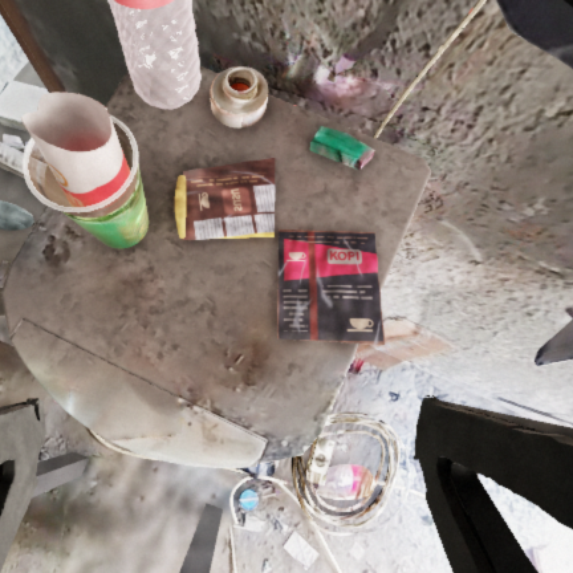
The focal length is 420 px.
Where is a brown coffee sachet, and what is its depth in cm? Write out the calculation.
Position in the image: (242, 204)
Edges: (175, 200), (274, 197)
Size in pixels = √((274 − 175)² + (200 − 197)²) = 99 px
Actual size ≈ 8.9 cm
Distance = focal length × actual size ÷ size in pixels = 420 × 8.9 ÷ 99 = 37.8 cm
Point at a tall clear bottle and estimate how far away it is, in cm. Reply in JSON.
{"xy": [163, 28], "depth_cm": 31.0}
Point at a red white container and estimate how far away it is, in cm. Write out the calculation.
Position in the image: (97, 162)
Edges: (47, 163), (113, 124)
Size in pixels = √((113 − 47)² + (163 − 124)²) = 77 px
Actual size ≈ 4.6 cm
Distance = focal length × actual size ÷ size in pixels = 420 × 4.6 ÷ 77 = 25.1 cm
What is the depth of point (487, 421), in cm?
6.8
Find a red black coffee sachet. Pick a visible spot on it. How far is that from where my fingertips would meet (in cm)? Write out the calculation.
Where the fingertips would meet: pixel (228, 425), depth ≈ 9.5 cm
Red black coffee sachet: pixel (332, 293), depth ≈ 35.6 cm
Ahead = object depth − fingertip depth = 35.6 − 9.5 = 26.1 cm
Right of the fingertips ≈ 8.3 cm
Down from the fingertips ≈ -2.5 cm
Distance = √(ahead² + right² + down²) = √(26.1² + 8.3² + (-2.5)²) = 27.5 cm
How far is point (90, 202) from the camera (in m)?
0.282
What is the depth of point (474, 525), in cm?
7.5
